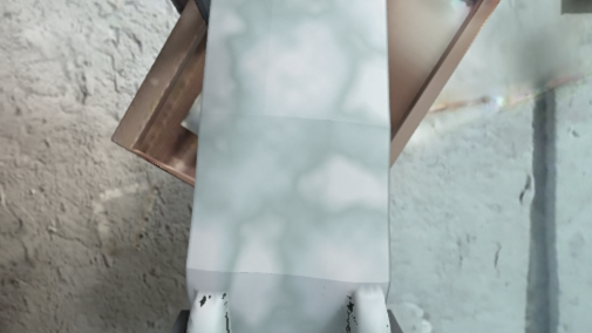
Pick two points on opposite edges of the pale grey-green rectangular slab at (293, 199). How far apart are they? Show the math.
Actual size ≈ 5.0 cm
Opposite edges: (193, 199), (388, 199)
Size in pixels = 388 − 193 = 195 px
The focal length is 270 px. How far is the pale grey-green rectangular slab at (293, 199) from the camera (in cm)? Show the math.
Depth = focal length × actual size ÷ size in pixels = 270 × 5.0 ÷ 195 = 6.9 cm
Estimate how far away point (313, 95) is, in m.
0.07
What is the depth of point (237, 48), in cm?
7.3
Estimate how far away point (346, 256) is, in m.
0.07
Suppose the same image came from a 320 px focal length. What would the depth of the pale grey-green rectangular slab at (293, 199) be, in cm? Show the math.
Depth = focal length × actual size ÷ size in pixels = 320 × 5.0 ÷ 195 = 8.2 cm
